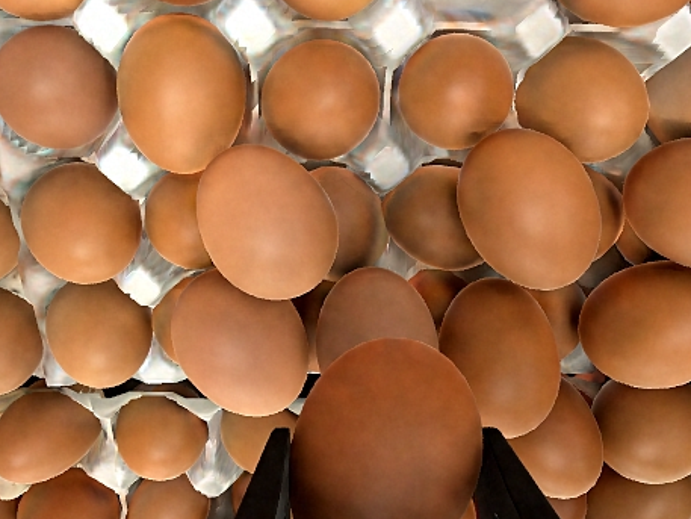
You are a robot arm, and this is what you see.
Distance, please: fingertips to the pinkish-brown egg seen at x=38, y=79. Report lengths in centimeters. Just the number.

15.0

